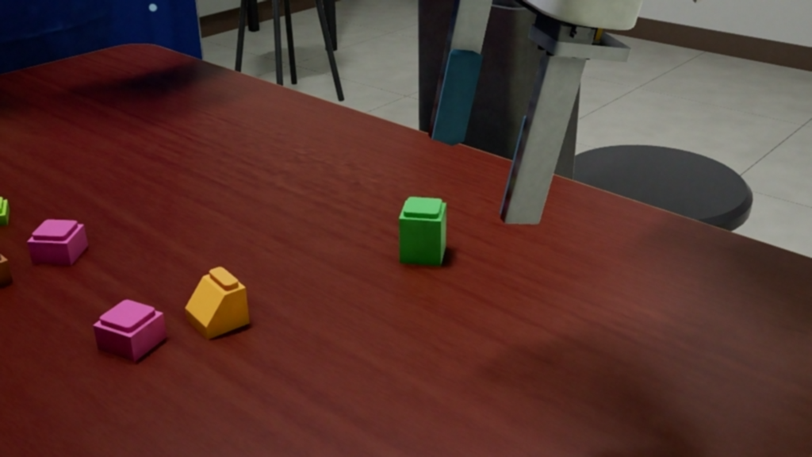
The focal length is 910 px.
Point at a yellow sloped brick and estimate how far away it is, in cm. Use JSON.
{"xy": [219, 312], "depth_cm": 60.5}
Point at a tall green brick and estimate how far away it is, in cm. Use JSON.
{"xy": [423, 235], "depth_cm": 68.2}
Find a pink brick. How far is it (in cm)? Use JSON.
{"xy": [113, 333], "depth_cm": 58.3}
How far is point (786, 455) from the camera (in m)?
0.503
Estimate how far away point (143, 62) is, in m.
1.159
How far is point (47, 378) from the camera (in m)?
0.572
